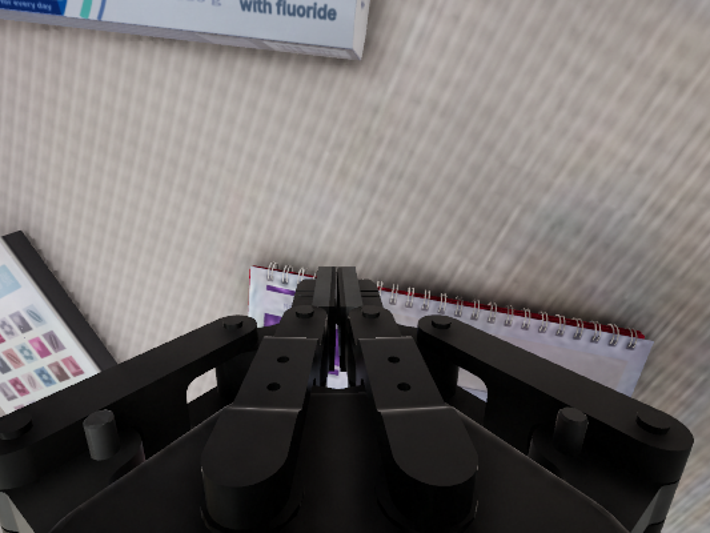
1. In this image, is pixel (x=205, y=109) over 330 mm away from the camera? (yes/no)
no
2. For this image, determine the depth of pixel (x=187, y=28).
169 mm from the camera.
3. What's the z-distance of pixel (x=694, y=332) from the camera?
I'd say 214 mm.
4. Can you tell if pixel (x=179, y=433) is more than 200 mm away from the camera? (yes/no)
no
5. Note to self: check how much farther pixel (x=299, y=291) is from the camera than pixel (x=358, y=469).
76 mm farther.
6. Judging from the image, how far is pixel (x=179, y=433) from pixel (x=299, y=291)?
It's about 61 mm.
